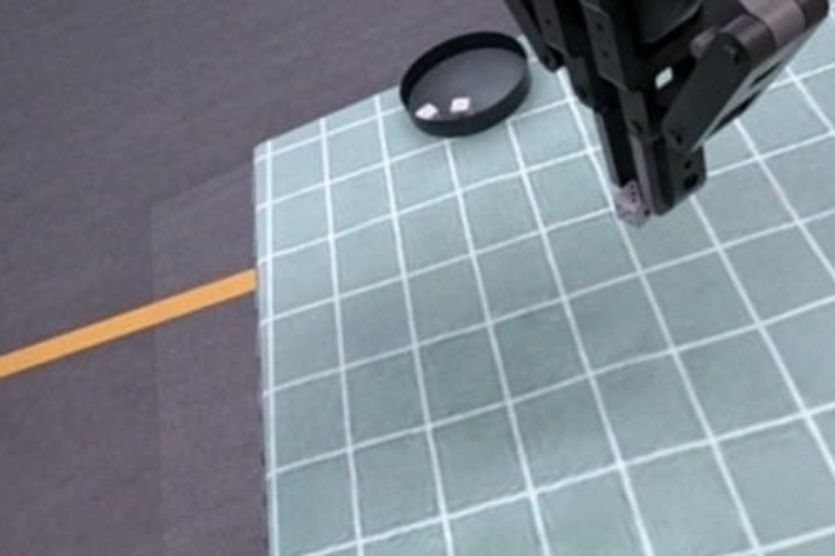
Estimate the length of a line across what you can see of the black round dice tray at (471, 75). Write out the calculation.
Real size ≈ 8.4 cm
Opposite edges: (402, 106), (529, 64)
Apparent size = sqrt((529 - 402)^2 + (106 - 64)^2) = 134 px
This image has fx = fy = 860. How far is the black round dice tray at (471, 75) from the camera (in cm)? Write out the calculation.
Distance from the camera = focal length * real size / apparent size = 860 * 8.4 / 134 = 53.9 cm
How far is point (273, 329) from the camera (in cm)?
46.7
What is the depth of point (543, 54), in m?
0.28
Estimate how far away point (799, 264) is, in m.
0.39
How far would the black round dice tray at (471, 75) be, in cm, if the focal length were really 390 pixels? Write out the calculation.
Distance from the camera = focal length * real size / apparent size = 390 * 8.4 / 134 = 24.4 cm
